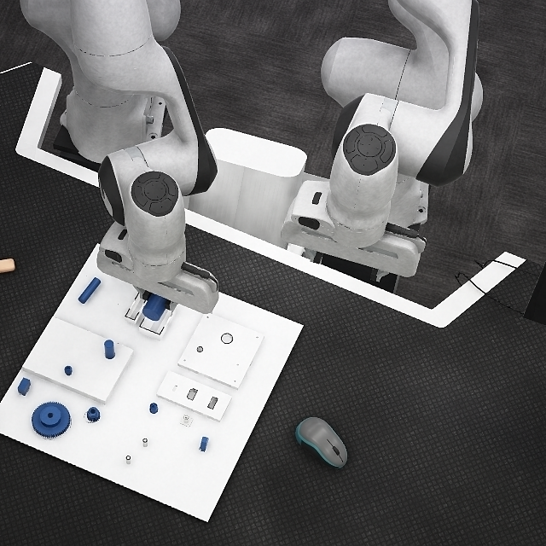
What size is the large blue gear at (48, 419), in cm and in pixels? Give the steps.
True span ≈ 6.0 cm
Opposite edges: (32, 425), (68, 413)
Span in the image = sqrt((68 - 32)^2 + (425 - 413)^2) = 38 px
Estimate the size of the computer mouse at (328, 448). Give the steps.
True span ≈ 9.5 cm
Opposite edges: (302, 422), (344, 464)
Span in the image = sqrt((344 - 302)^2 + (464 - 422)^2) = 59 px
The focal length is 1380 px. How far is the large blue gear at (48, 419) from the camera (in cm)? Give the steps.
Depth = focal length * true span / span in the image = 1380 * 6.0 / 38 = 217.9 cm
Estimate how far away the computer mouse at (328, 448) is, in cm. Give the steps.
Depth = focal length * true span / span in the image = 1380 * 9.5 / 59 = 222.2 cm
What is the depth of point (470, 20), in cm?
185.1
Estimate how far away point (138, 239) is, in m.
2.026
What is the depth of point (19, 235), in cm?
237.5
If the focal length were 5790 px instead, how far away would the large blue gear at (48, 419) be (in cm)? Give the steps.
Depth = focal length * true span / span in the image = 5790 * 6.0 / 38 = 914.2 cm
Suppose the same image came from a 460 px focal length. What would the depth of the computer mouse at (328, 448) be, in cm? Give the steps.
Depth = focal length * true span / span in the image = 460 * 9.5 / 59 = 74.1 cm
